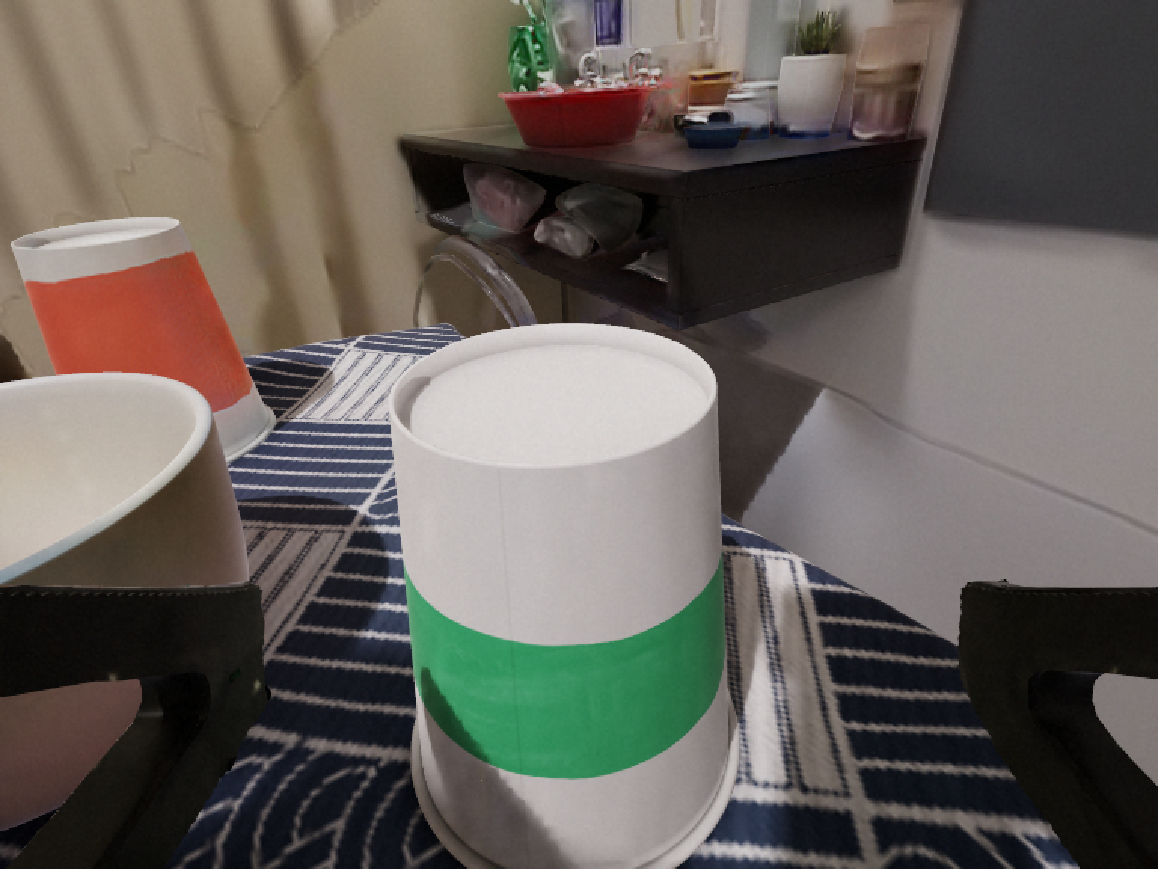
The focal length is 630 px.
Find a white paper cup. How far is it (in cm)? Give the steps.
Position in the image: (504, 429)
Edges: (407, 608), (723, 589)
Apparent size = sqrt((723 - 407)^2 + (608 - 589)^2) = 317 px
Physical size: about 5.5 cm
Depth = focal length * physical size / apparent size = 630 * 5.5 / 317 = 10.9 cm
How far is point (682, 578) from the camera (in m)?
0.100
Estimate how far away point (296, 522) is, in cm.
22.5
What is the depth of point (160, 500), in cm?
12.4
